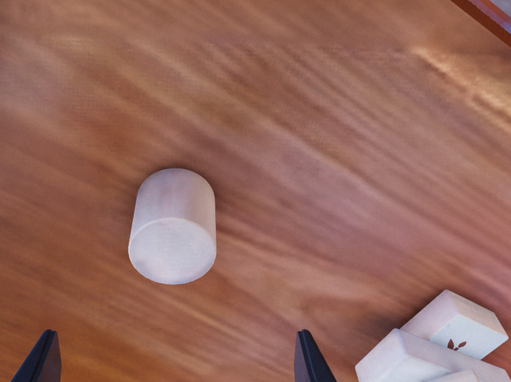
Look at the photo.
How long is the small cylinder at column 158, row 241 physically? I need it in centimetres. -> roughly 4.1 cm
Am I right that the small cylinder at column 158, row 241 is wider than 7 cm? -> no
How far is the small cylinder at column 158, row 241 from the block at column 467, row 332? I need it in centimetres. -> roughly 14.1 cm
